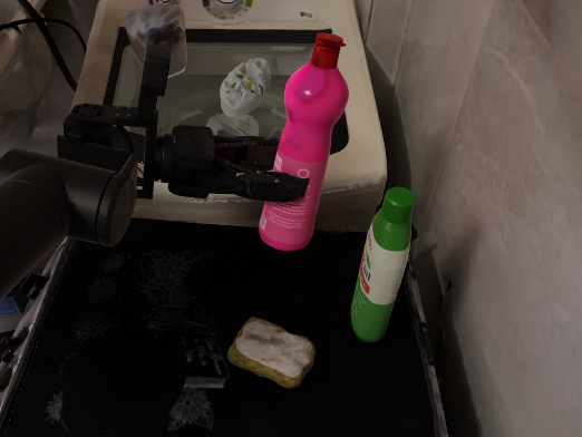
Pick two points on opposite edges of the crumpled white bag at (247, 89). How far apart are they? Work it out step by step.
Physical size ≈ 7.8 cm
Edges: (230, 72), (260, 102)
Size in the image = sqrt((260 - 230)^2 + (102 - 72)^2) = 42 px
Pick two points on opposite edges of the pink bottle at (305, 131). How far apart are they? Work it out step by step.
Physical size ≈ 26.2 cm
Edges: (275, 248), (332, 34)
Size in the image = sqrt((332 - 275)^2 + (248 - 34)^2) = 221 px
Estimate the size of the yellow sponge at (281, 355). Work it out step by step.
Physical size ≈ 9.5 cm
Edges: (236, 336), (310, 368)
Size in the image = sqrt((310 - 236)^2 + (368 - 336)^2) = 81 px
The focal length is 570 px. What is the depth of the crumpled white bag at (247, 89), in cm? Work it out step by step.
Depth = focal length * physical size / size in the image = 570 * 7.8 / 42 = 105.9 cm
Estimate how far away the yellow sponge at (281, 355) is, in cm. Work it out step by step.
Depth = focal length * physical size / size in the image = 570 * 9.5 / 81 = 66.9 cm
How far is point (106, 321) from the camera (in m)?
0.707
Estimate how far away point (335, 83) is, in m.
0.591
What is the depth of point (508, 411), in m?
0.639
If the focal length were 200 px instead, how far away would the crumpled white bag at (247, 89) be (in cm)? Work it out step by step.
Depth = focal length * physical size / size in the image = 200 * 7.8 / 42 = 37.1 cm
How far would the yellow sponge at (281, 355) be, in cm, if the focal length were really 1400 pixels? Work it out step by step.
Depth = focal length * physical size / size in the image = 1400 * 9.5 / 81 = 164.2 cm
